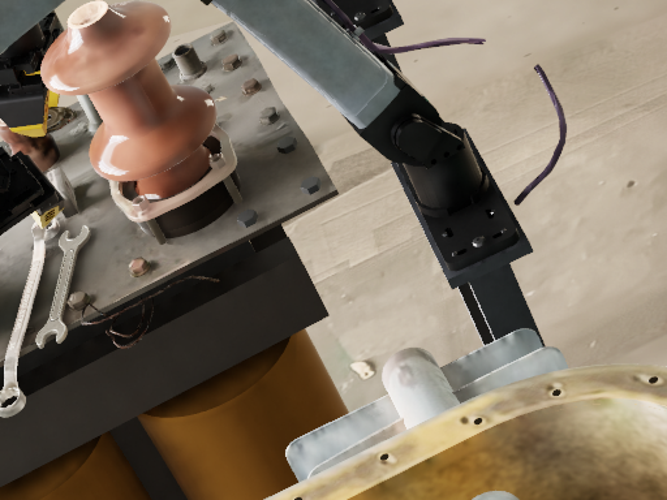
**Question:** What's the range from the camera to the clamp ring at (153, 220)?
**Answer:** ~1.95 m

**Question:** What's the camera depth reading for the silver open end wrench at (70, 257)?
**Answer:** ~2.00 m

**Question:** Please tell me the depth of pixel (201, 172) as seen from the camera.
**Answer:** ~1.96 m

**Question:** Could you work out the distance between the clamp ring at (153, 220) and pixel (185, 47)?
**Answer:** ~0.31 m

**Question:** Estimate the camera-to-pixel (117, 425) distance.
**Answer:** ~2.14 m

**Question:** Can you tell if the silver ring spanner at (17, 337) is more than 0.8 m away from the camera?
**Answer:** Yes

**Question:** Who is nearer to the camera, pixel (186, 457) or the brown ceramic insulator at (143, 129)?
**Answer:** The brown ceramic insulator at (143, 129)

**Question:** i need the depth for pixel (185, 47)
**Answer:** ~2.20 m

